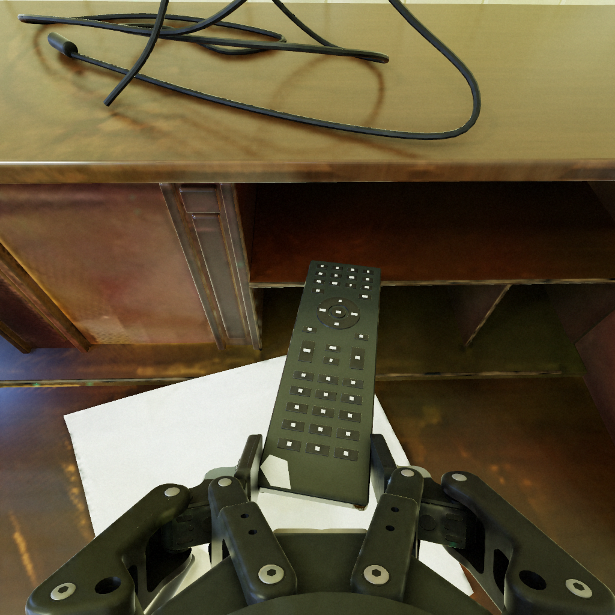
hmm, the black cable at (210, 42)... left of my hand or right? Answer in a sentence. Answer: The black cable at (210, 42) is positioned to the gripper's left.
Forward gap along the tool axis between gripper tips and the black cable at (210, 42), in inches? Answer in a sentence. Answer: In the pointing direction, the distance still to close between the jaws and the black cable at (210, 42) is 3.0in.
